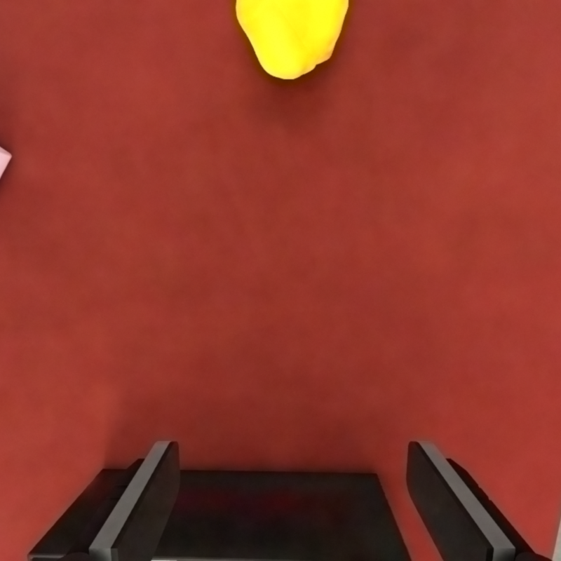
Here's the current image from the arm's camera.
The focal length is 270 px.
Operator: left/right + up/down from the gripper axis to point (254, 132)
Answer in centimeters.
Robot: Left 2.4 cm, then up 16.9 cm
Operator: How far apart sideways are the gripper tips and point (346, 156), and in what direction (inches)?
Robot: Right 1.9 in
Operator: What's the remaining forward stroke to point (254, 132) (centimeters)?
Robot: 12.5 cm
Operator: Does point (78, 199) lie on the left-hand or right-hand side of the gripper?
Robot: Left
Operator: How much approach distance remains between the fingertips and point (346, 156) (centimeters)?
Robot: 12.4 cm
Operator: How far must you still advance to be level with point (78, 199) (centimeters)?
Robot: 12.5 cm
